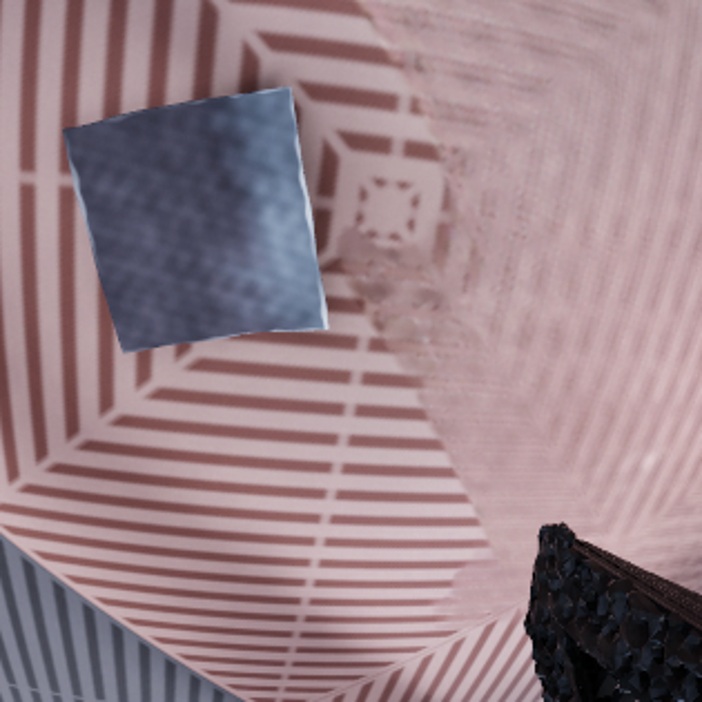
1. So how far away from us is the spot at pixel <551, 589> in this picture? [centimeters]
9.0cm.
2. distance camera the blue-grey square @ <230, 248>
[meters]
Roughly 0.182m.
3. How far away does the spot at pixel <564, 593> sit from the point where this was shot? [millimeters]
86mm, roughly.
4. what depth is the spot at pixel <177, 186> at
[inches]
Roughly 6.7in.
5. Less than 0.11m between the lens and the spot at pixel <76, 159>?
No
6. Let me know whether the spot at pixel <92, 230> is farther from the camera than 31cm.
No
